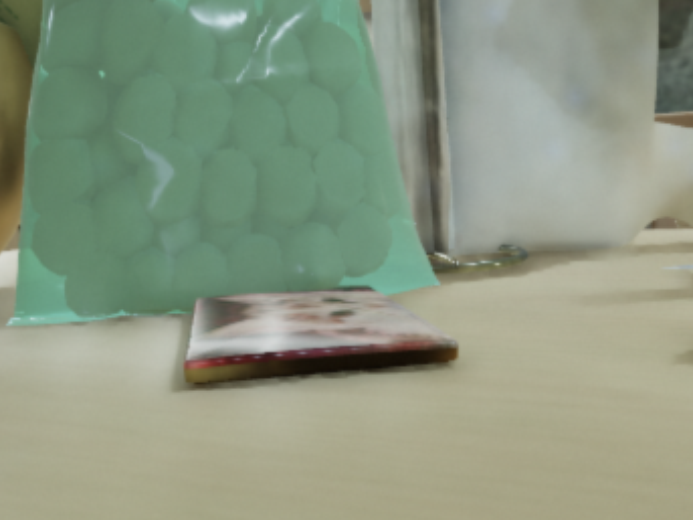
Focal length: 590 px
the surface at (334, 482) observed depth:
10.1 cm
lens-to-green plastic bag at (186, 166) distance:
23.2 cm
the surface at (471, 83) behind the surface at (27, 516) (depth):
28.7 cm
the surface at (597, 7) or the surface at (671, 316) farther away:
The surface at (597, 7)
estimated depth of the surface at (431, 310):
23.5 cm
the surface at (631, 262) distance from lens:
34.4 cm
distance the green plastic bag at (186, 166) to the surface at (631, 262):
25.2 cm
